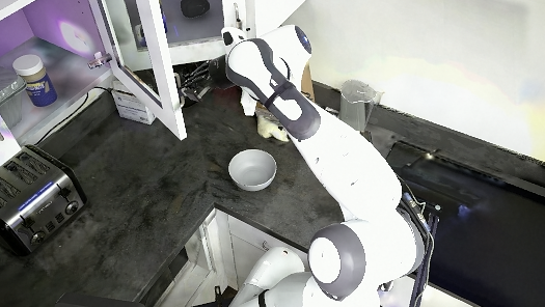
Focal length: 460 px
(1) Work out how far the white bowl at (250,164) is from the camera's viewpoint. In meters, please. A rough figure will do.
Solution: 1.7
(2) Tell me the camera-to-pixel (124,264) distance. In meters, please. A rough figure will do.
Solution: 1.5
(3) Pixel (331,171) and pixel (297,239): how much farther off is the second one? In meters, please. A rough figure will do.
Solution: 0.8
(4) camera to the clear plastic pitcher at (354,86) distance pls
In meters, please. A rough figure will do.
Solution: 1.7
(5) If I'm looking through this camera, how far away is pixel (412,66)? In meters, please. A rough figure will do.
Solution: 1.6
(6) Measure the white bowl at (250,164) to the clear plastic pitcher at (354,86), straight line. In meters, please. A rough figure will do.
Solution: 0.5
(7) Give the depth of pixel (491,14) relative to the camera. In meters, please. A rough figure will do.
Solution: 1.4
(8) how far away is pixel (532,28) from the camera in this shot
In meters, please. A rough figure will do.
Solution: 1.3
